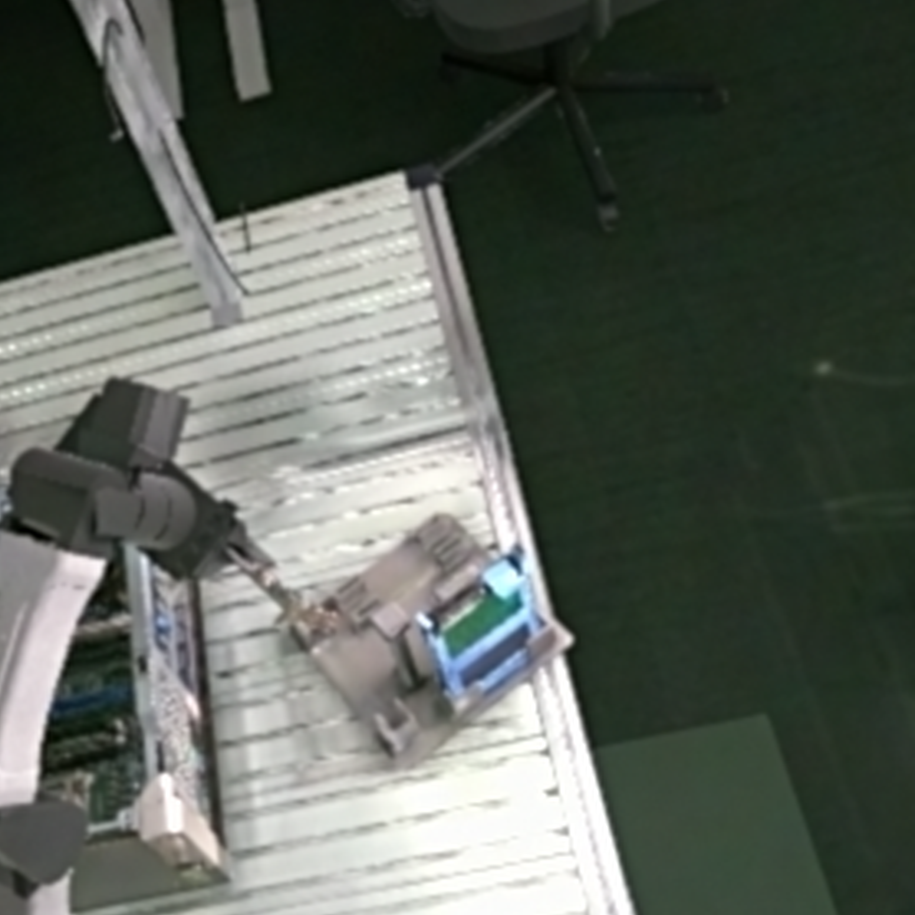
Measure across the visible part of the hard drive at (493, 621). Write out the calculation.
Real span ~ 11.5 cm
Opposite edges: (437, 664), (532, 592)
Span in pixels = sqrt((532 - 437)**2 + (664 - 592)**2) = 119 px
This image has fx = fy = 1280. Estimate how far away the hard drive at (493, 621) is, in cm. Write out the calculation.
Depth = focal length * real span / span in pixels = 1280 * 11.5 / 119 = 123.7 cm
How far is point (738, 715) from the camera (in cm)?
205.8
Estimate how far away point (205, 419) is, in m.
1.553
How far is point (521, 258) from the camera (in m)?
2.628
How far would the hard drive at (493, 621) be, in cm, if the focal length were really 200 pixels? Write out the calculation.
Depth = focal length * real span / span in pixels = 200 * 11.5 / 119 = 19.3 cm
